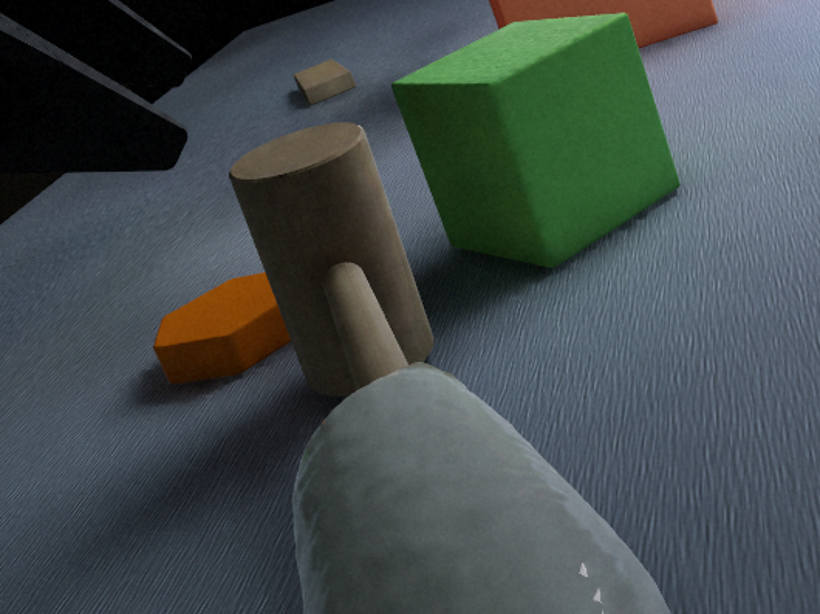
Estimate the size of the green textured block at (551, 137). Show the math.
Physical size ≈ 8.0 cm
Endpoints: (428, 184), (654, 99)
Size in pixels = √((654 − 428)² + (184 − 99)²) = 241 px
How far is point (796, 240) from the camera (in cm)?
33.0
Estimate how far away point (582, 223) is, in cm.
37.0
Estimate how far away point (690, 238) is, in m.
0.35
